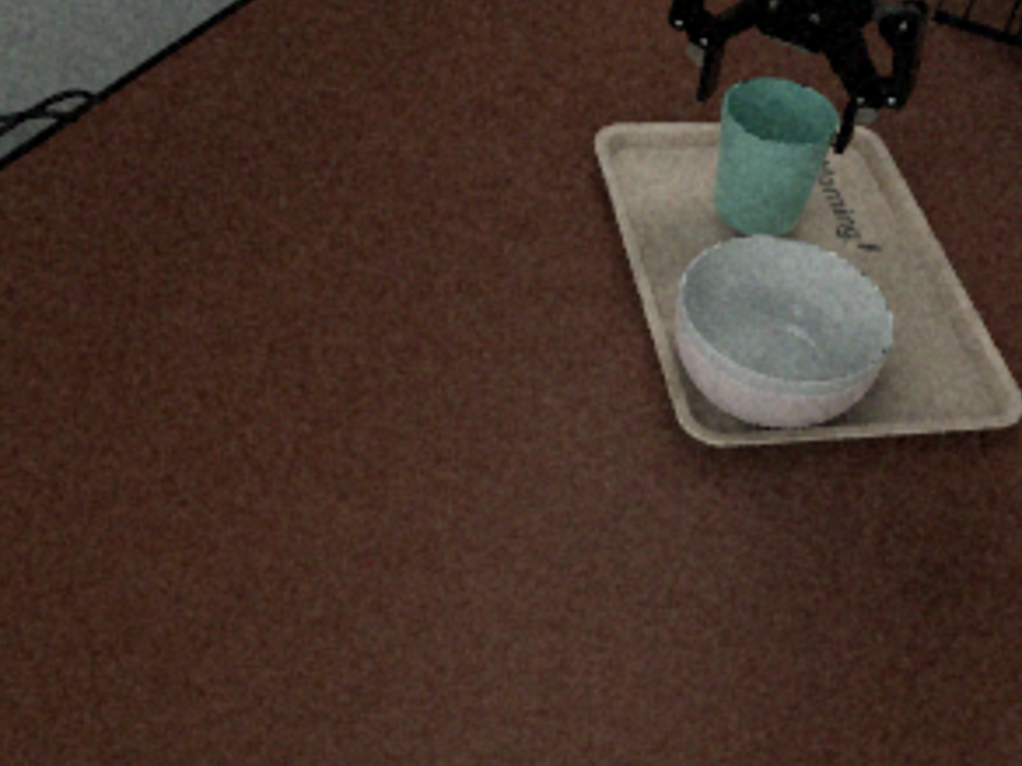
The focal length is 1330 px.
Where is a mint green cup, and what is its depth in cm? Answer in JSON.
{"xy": [757, 127], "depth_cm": 87.6}
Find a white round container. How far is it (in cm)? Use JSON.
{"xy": [785, 365], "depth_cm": 76.4}
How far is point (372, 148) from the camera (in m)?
0.883
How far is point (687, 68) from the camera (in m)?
1.012
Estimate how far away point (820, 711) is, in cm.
62.7
